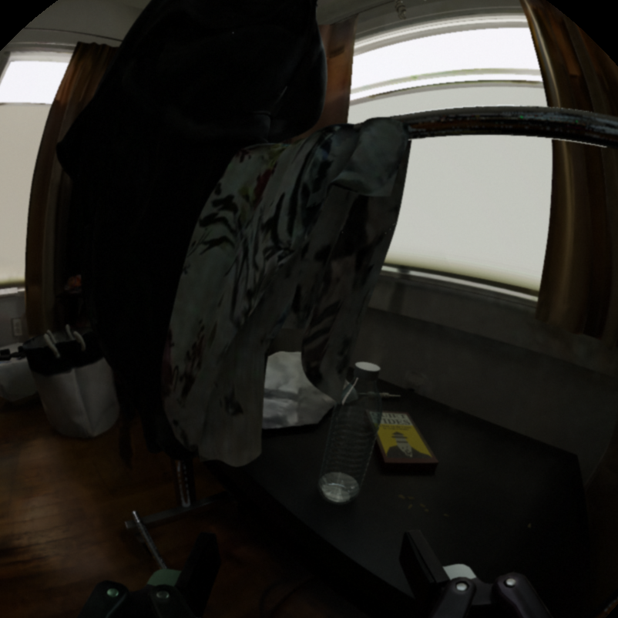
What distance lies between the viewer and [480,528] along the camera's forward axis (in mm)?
265

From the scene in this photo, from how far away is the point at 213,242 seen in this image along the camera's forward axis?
25.7cm

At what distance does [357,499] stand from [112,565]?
69.4cm

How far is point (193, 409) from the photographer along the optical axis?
286 mm

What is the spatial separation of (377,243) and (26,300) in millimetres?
1823

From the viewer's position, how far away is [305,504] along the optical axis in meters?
0.32

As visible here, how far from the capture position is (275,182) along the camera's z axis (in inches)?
8.78

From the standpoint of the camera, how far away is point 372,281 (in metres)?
0.24

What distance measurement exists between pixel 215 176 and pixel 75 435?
122.9 cm

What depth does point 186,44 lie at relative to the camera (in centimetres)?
32.2

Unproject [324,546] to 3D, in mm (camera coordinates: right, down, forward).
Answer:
(20, 286, 261)

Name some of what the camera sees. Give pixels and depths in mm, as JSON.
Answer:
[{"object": "floral cloth", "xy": [228, 278], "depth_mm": 246}, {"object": "clothes rack", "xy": [436, 127], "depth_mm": 150}, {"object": "yellow book", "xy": [394, 450], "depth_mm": 438}, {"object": "clear plastic bottle", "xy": [356, 412], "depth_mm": 300}]

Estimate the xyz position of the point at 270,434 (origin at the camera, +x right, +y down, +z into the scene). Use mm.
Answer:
(-71, 227, 482)

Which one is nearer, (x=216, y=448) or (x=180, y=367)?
(x=180, y=367)

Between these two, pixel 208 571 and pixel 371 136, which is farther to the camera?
pixel 371 136

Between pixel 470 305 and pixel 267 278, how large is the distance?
0.96 meters

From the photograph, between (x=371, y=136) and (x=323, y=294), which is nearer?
(x=371, y=136)

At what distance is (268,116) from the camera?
0.30m
